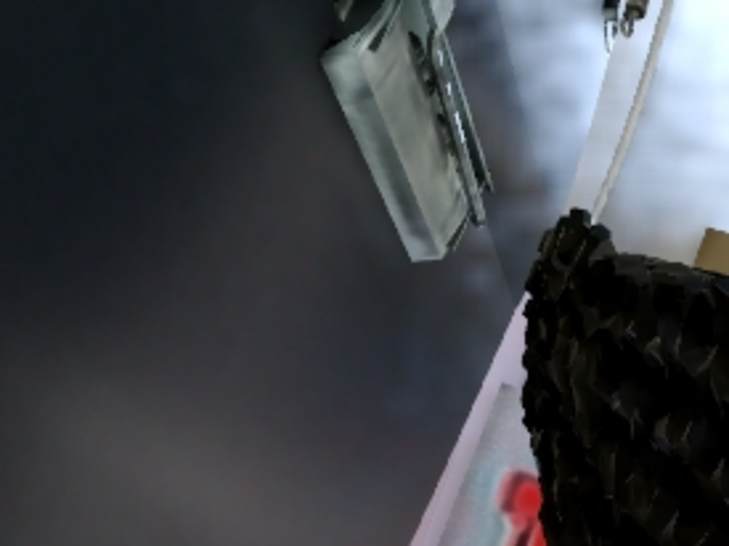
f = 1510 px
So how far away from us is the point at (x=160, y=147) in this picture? 24.9 centimetres from the camera.
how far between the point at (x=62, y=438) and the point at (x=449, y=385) Close to 20.7 centimetres.
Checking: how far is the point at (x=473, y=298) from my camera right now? It's about 43.7 centimetres away.
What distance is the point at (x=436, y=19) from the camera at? The point at (x=436, y=19) sits about 29.6 centimetres away.
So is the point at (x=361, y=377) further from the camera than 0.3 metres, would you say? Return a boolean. true
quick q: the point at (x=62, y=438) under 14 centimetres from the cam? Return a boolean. false
